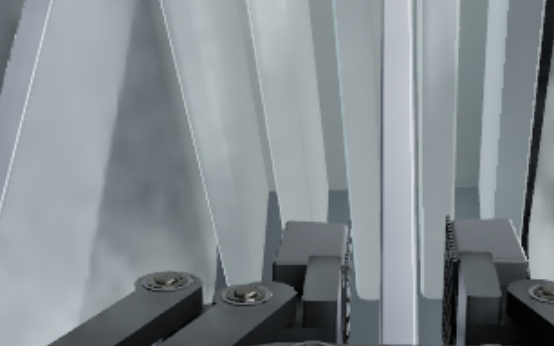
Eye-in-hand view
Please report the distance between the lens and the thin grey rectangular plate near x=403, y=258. 186 millimeters
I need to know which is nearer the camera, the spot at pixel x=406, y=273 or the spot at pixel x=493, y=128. the spot at pixel x=406, y=273
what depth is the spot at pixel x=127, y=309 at 130 millimeters
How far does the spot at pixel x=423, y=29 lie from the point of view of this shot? 319 millimeters
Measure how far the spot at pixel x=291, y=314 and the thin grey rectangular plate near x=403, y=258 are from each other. 57 millimeters
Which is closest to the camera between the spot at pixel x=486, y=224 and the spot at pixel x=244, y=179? the spot at pixel x=486, y=224
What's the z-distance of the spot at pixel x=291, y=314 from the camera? 132 millimeters
